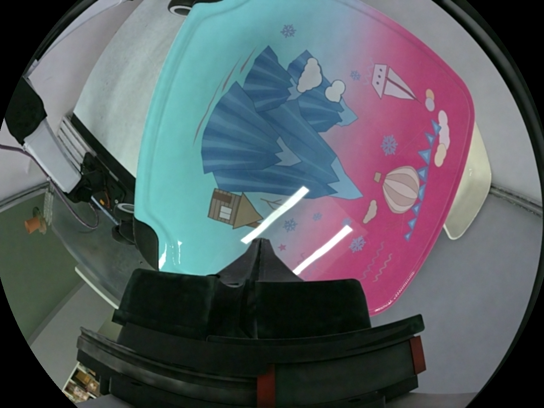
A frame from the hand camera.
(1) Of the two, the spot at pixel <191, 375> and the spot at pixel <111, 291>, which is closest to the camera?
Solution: The spot at pixel <191, 375> is closest.
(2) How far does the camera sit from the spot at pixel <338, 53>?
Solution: 0.130 m, roughly.
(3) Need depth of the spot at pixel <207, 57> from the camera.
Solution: Estimated at 0.129 m.
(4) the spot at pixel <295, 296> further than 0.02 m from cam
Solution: yes
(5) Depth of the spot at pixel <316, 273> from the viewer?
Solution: 0.202 m from the camera.
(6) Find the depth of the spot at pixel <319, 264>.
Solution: I'd estimate 0.197 m.
